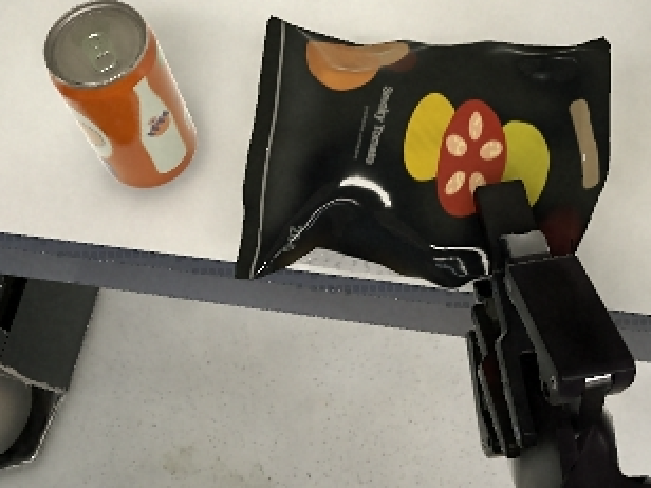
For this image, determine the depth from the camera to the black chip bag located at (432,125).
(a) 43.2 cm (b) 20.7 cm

(a) 43.2 cm

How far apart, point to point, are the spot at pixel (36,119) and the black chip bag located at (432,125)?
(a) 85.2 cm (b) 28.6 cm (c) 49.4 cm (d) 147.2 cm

(b) 28.6 cm

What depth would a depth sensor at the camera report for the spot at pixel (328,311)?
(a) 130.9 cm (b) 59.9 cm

(b) 59.9 cm

